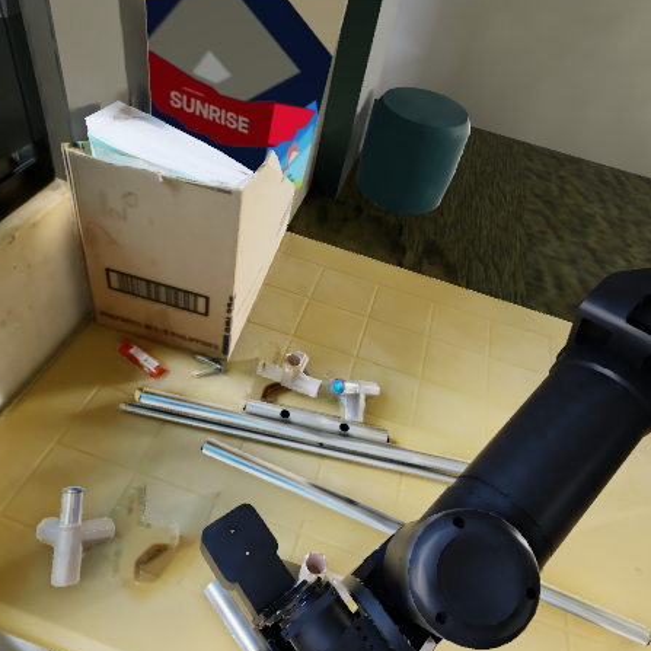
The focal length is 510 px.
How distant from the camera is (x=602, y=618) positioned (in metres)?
0.596

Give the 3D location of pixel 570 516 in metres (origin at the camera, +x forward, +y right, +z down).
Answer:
(0.333, 0.157, 0.123)

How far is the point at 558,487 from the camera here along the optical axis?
33.1 centimetres

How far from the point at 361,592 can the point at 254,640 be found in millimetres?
260

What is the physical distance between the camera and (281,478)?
0.635 metres

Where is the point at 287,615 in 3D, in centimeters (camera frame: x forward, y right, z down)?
(31.7, -2.4, 18.2)

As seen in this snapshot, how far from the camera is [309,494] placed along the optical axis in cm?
63.1

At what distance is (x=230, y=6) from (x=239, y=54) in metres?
0.063

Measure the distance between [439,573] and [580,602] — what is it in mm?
428

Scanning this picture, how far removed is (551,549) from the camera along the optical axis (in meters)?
0.330

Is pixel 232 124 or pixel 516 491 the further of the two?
pixel 232 124

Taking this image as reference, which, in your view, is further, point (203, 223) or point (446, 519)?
point (203, 223)

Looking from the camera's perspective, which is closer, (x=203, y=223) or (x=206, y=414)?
(x=203, y=223)

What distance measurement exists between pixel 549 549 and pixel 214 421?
461 millimetres

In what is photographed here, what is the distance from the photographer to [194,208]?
0.586 metres

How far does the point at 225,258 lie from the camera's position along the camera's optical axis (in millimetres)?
627

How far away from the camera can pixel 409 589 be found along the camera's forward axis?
30.1 cm
